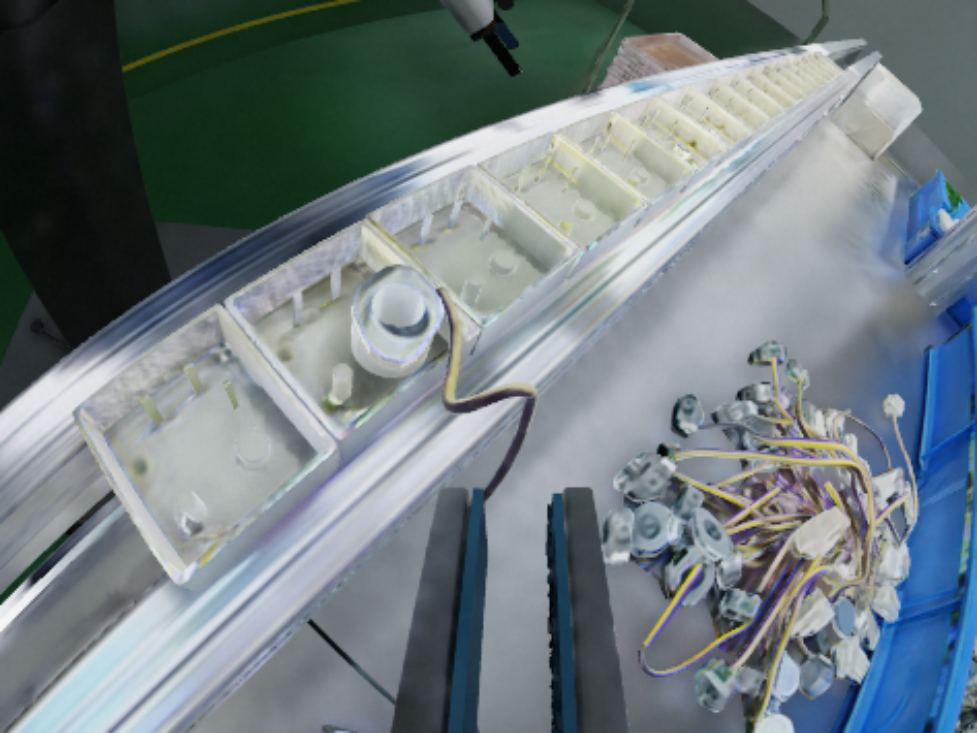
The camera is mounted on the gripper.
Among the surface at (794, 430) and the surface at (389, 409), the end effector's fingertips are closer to the surface at (389, 409).
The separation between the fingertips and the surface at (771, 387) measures 28.2 cm.
